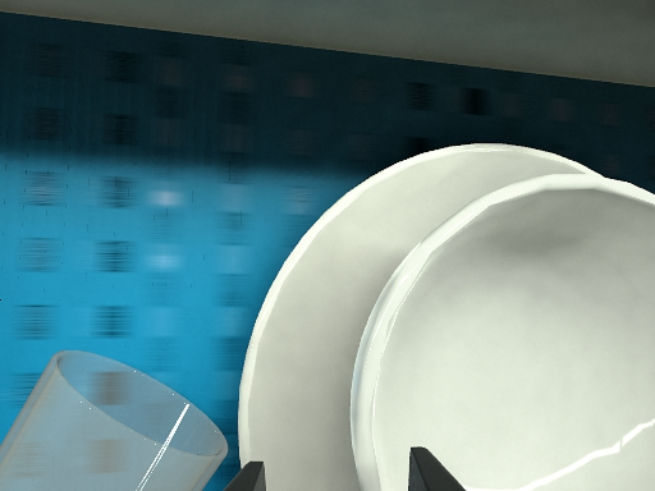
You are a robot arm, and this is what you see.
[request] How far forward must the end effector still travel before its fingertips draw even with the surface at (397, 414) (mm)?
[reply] About 44 millimetres, forward only.
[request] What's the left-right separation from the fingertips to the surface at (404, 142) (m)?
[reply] Roughly 0.023 metres to the right.
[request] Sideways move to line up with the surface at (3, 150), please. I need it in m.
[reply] It's 0.094 metres to the left.
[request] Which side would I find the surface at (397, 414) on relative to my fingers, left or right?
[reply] The answer is right.
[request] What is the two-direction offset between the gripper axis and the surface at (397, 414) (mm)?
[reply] Shift 17 millimetres to the right and 18 millimetres down.
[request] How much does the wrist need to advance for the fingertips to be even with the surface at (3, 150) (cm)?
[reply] Estimated 6.9 centimetres.
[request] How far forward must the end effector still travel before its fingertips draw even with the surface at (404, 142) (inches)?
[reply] Close to 3.9 inches.
